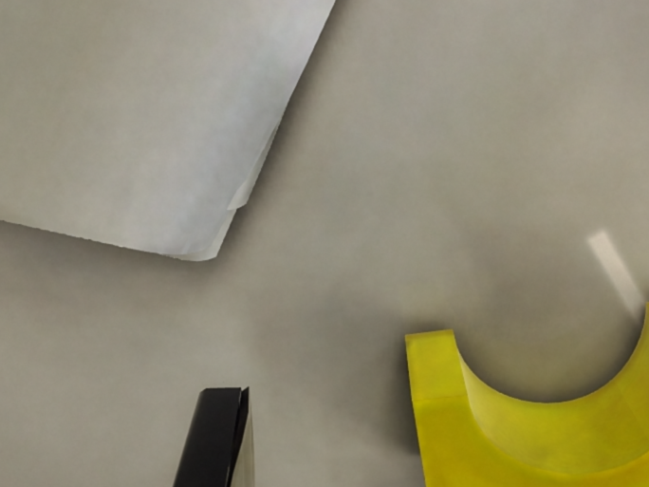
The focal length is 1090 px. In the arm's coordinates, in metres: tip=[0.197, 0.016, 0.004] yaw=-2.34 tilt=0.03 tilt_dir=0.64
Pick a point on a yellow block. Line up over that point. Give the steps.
Yellow block: pixel (627, 447)
Spot straight below the gripper: (484, 278)
Offset right in the picture ≈ 0.024 m
Offset up in the picture ≈ -0.024 m
Picture right, in the arm's axes = (cos(yaw), sin(yaw)) = (cos(-2.34), sin(-2.34)) = (-0.696, -0.718)
Picture up, in the arm's axes = (-sin(yaw), cos(yaw)) = (0.718, -0.696)
Move = offset right · picture right + offset up · picture up = 0.024 · (-0.696, -0.718) + (-0.024) · (0.718, -0.696) = (-0.034, -0.001) m
Target = tip + move = (0.197, 0.016) + (-0.034, -0.001) = (0.163, 0.015) m
Distance to move = √((-0.034)² + (-0.001)²) = 0.034 m
Lined up to begin with (within 0.02 m)? 0.034 ≥ 0.02, so no
